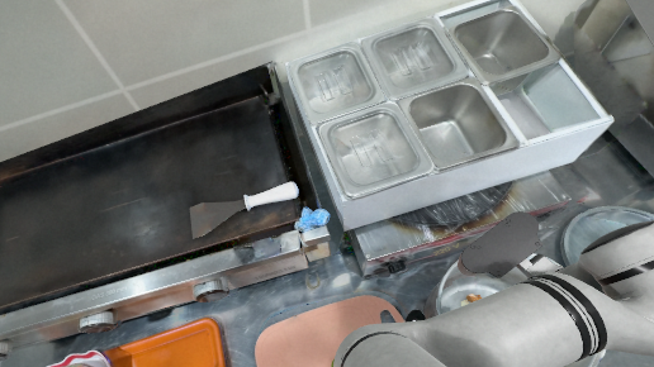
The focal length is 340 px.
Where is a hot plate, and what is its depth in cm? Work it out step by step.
Pixel: (445, 233)
Edges: (356, 257), (567, 193)
Span in the image = sqrt((567 - 356)^2 + (257 - 193)^2) = 220 px
True span: about 45.1 cm
Distance = focal length * true span / span in the image = 340 * 45.1 / 220 = 69.7 cm
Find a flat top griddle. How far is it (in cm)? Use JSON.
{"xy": [39, 276], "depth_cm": 71.6}
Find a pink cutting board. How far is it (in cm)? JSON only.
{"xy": [279, 357], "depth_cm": 76.4}
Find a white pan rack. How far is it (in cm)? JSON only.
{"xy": [562, 114], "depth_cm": 70.8}
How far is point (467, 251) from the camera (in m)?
0.400
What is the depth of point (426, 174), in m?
0.613
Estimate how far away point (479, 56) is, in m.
0.801
